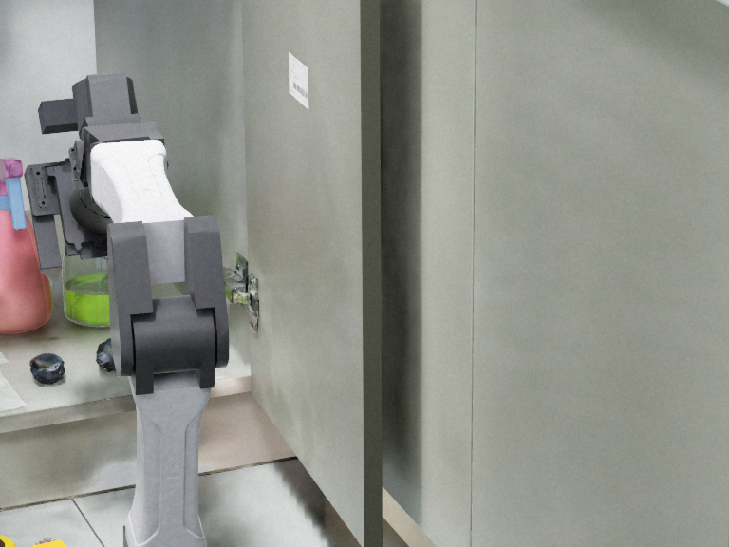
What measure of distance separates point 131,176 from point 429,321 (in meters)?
0.30

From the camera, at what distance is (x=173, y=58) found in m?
2.89

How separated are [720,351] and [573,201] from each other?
0.782ft

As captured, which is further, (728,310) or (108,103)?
(108,103)

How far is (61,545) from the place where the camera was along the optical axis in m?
2.64

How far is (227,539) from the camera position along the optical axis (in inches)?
105.44

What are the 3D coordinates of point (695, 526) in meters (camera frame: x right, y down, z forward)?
(0.240, 0.184, 1.947)

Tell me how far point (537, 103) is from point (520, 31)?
5.9 centimetres

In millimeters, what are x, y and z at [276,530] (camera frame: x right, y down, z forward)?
(-88, 258, 2697)

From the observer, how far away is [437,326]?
237.0 centimetres

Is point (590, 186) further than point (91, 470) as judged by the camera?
No

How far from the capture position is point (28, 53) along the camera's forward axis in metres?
3.16

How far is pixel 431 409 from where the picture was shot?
2413mm

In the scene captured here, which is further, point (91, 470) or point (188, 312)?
point (91, 470)

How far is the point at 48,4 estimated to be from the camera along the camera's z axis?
10.317 feet

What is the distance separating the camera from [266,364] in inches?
106.31

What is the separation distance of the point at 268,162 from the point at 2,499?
46.0 centimetres
